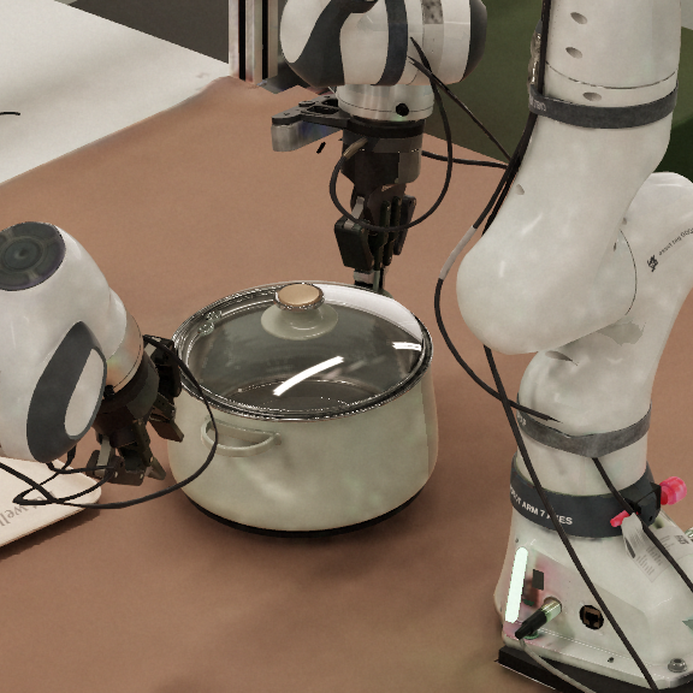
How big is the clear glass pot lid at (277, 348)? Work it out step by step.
Real size ~ 22.6 cm
Edges: (176, 348), (425, 348)
Size in the image = 425 - 176 = 249 px
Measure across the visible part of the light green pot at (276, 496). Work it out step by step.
Real size ~ 24.1 cm
Edges: (188, 499), (435, 401)
Size in the image = sqrt((435 - 188)**2 + (499 - 401)**2) = 266 px
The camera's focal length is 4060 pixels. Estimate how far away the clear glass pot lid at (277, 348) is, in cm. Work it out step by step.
Distance from the camera = focal length * real size / size in the image = 4060 * 22.6 / 249 = 368.5 cm
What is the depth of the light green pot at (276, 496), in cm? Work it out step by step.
Distance from the camera = focal length * real size / size in the image = 4060 * 24.1 / 266 = 367.8 cm
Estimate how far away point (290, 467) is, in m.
3.621
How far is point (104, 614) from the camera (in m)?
3.570
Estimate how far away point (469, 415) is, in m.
3.884
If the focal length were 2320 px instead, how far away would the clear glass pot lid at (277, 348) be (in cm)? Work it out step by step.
Distance from the camera = focal length * real size / size in the image = 2320 * 22.6 / 249 = 210.6 cm
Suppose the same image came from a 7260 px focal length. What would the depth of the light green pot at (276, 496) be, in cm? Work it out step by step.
Distance from the camera = focal length * real size / size in the image = 7260 * 24.1 / 266 = 657.8 cm
